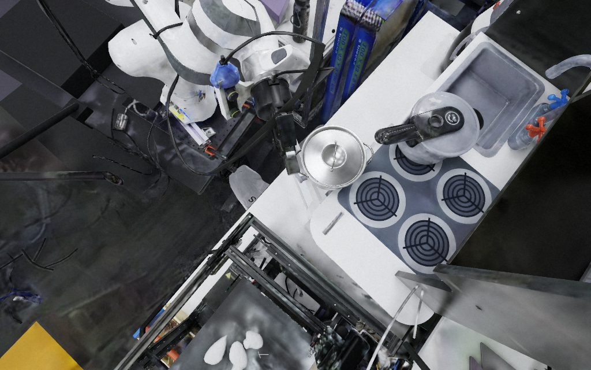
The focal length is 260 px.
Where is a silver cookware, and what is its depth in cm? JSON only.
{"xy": [329, 168], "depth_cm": 46.1}
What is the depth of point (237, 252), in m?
0.504
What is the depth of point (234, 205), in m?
1.812
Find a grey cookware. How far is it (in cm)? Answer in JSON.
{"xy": [448, 137], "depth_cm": 46.1}
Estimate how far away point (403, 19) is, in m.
1.307
